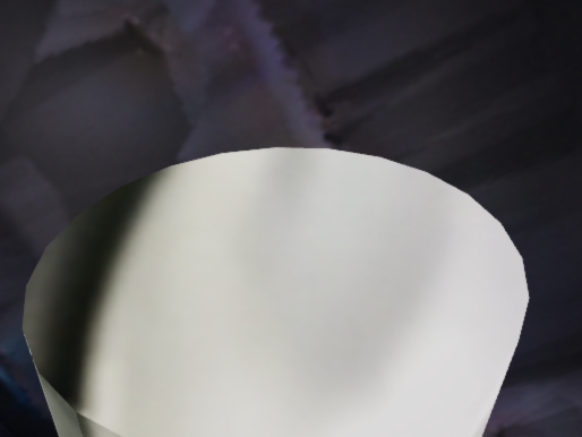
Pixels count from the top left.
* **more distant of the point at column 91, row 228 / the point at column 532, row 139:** the point at column 532, row 139
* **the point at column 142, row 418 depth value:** 43 millimetres
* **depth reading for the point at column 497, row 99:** 146 millimetres
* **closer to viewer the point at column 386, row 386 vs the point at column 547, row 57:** the point at column 386, row 386
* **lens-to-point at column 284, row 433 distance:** 43 millimetres
